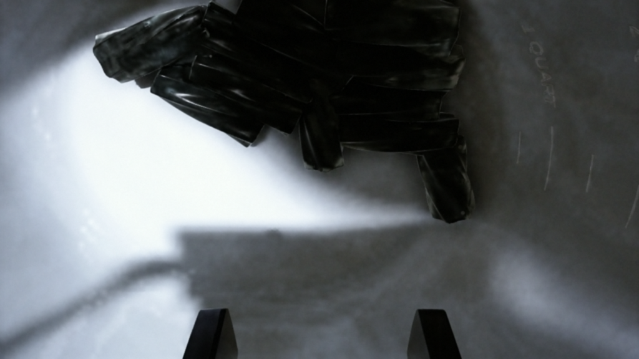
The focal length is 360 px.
What's the range from the camera to pixel (x=363, y=134)? Answer in centimetres. Round it. Number only.
Answer:
14
How far are you from pixel (x=516, y=232)? Measure from the fingertips. Answer in centimetres. Round it. Number only.
Answer:
9
How far does pixel (x=169, y=289) lie from the point of view of this shot? Answer in centimetres. Round it. Number only.
Answer:
19
how far is pixel (x=169, y=289) off the gripper centerline, left or right? Answer in centimetres. Round it. Number only. Use signs: + is right.
Answer:
-8
